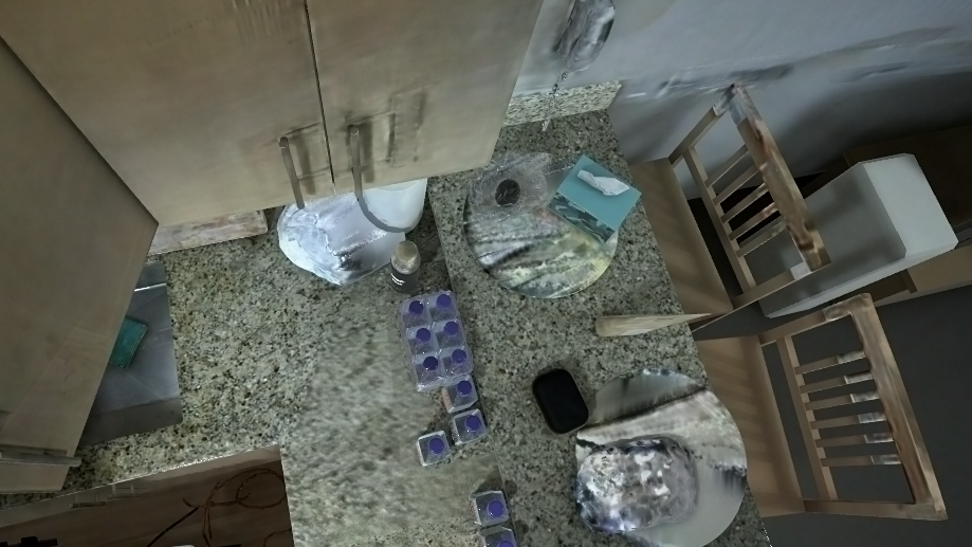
Wider than 0.06 metres? I mean the small black case.
yes
Is the chair @ (731, 380) farther from the camera than the small black case, or is it the other way around?
The chair is further.
Looking at this picture, how long is the small black case (m)?
Somewhere around 0.13 metres.
